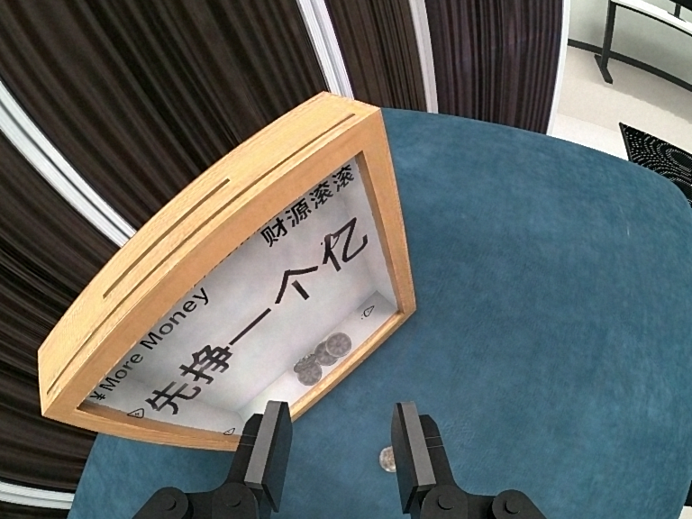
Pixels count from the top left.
Has the wooden money box located at (269, 308) got more than 7 cm of space between it and the camera? True or false?
true
Need depth of pixel (111, 170) from the camera.
about 36.0 cm
How far is pixel (40, 305) from me, looking through this camera?
about 27.5 cm
